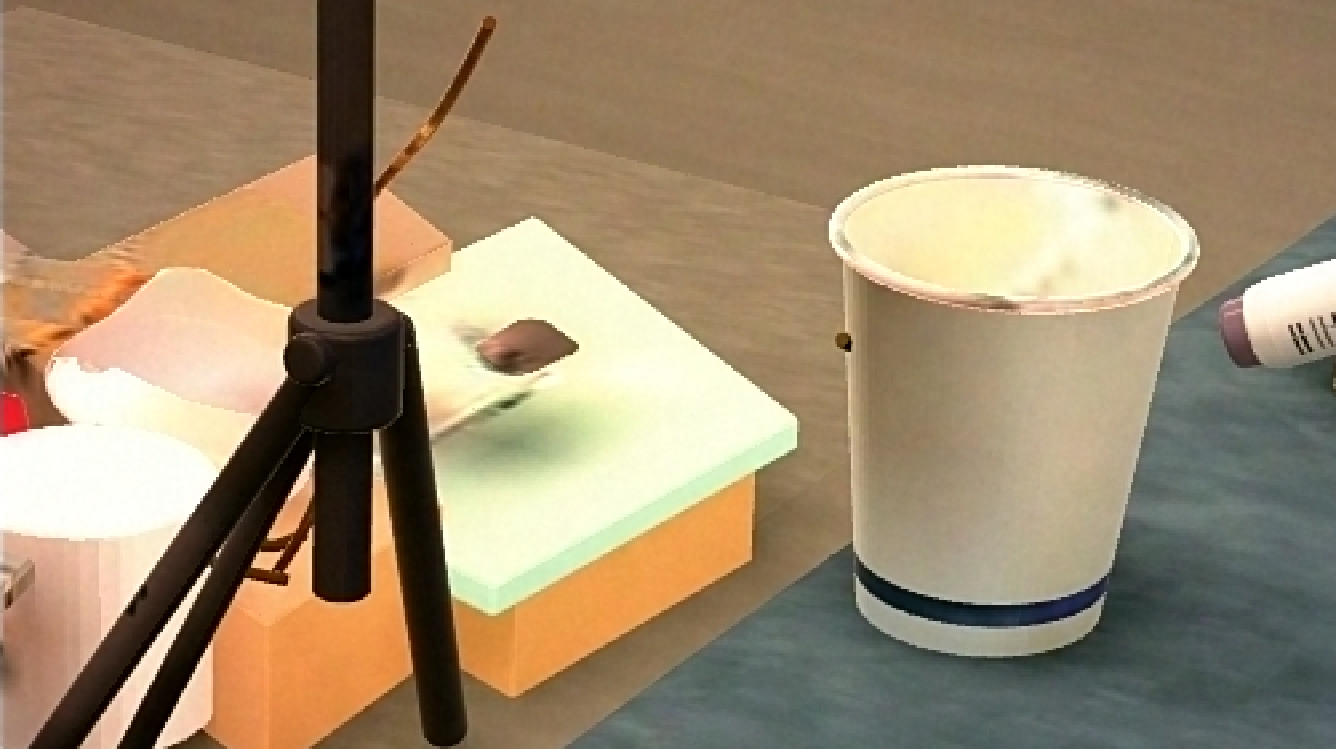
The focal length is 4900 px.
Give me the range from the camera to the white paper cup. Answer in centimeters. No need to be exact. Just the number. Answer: 104
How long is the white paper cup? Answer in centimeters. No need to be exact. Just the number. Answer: 11
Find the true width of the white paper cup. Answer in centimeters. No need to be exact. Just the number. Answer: 6
